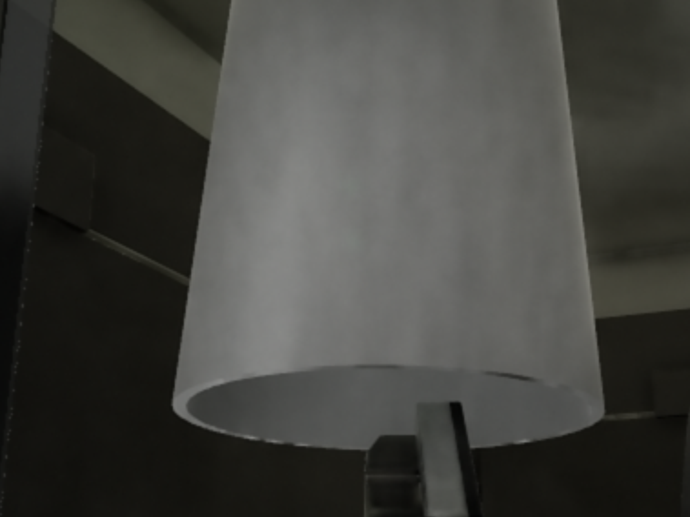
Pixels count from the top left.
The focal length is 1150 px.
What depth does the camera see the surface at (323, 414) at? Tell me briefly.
The depth is 206 millimeters.
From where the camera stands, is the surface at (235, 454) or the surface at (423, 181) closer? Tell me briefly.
It's the surface at (423, 181).
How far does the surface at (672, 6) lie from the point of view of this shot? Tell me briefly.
Estimated at 251 millimeters.
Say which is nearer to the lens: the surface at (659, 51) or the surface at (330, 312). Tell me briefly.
It's the surface at (330, 312).
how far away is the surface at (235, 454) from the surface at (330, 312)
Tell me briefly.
122 millimeters or so.
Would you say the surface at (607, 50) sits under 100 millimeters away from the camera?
No
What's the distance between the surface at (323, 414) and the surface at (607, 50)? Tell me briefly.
My estimate is 121 millimeters.
